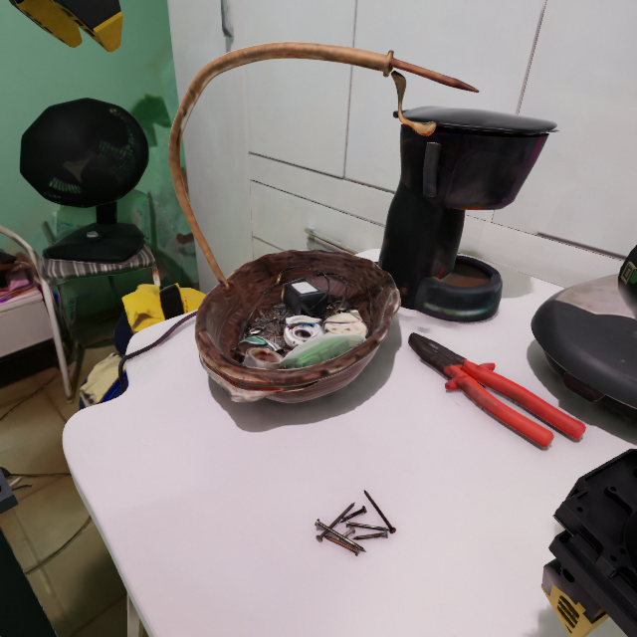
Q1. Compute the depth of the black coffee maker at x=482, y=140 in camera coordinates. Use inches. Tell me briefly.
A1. 20.6 inches.

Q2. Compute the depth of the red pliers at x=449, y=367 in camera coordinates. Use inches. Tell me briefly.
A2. 20.1 inches.

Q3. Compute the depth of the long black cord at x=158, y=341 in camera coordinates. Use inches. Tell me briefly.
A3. 21.6 inches.

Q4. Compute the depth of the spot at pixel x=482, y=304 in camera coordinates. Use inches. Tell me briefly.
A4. 24.3 inches.

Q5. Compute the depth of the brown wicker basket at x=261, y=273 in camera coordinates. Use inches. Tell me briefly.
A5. 24.5 inches.

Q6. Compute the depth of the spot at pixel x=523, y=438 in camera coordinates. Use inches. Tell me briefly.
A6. 17.5 inches.

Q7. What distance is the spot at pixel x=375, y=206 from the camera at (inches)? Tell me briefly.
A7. Maybe 40.0 inches.

